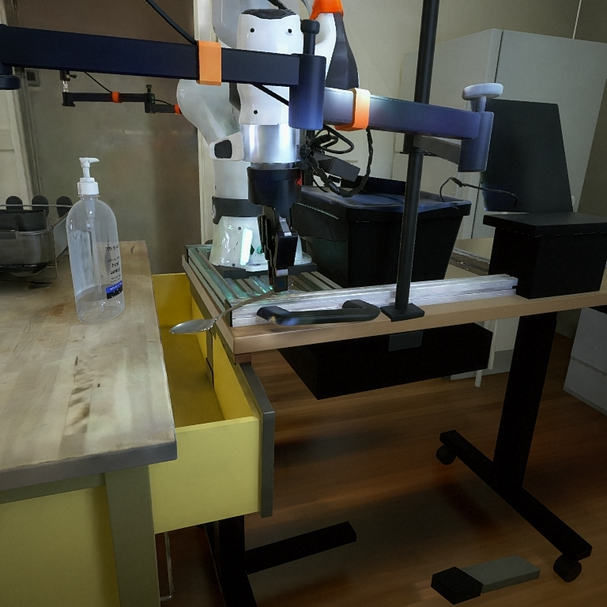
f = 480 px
the silver spoon at <179, 329> z-depth: 701 millimeters
camera depth of pixel <111, 539>: 629 millimeters
front-most of pixel <75, 99>, the clear pump bottle at <85, 231>: The clear pump bottle at <85, 231>
the plate rack at <35, 251> to pixel <75, 99> dist: 595 millimeters
estimated depth of the plate rack at <35, 251>: 945 millimeters
